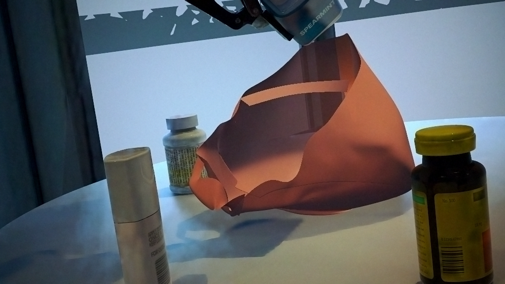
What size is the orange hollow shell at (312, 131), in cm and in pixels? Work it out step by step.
Physical size ~ 21.2 cm
Edges: (194, 165), (397, 107)
Size in pixels = sqrt((397 - 194)**2 + (165 - 107)**2) = 211 px
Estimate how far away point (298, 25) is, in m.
0.621
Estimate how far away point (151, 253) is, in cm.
47.1
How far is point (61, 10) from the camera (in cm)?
139.1
